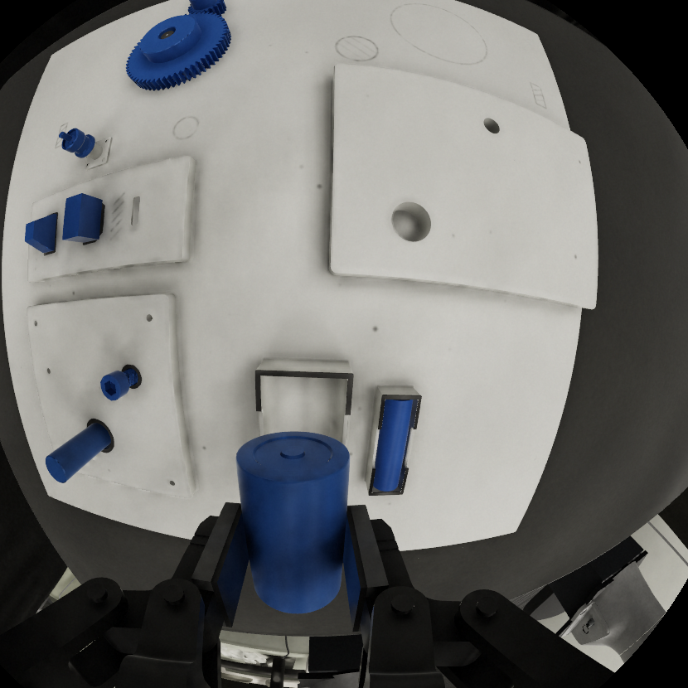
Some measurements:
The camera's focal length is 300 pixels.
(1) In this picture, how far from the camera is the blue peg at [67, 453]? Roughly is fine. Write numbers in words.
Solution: Nine centimetres.
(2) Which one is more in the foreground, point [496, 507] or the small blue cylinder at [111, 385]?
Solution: The small blue cylinder at [111, 385].
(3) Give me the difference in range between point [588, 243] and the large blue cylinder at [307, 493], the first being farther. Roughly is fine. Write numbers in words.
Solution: Six centimetres.
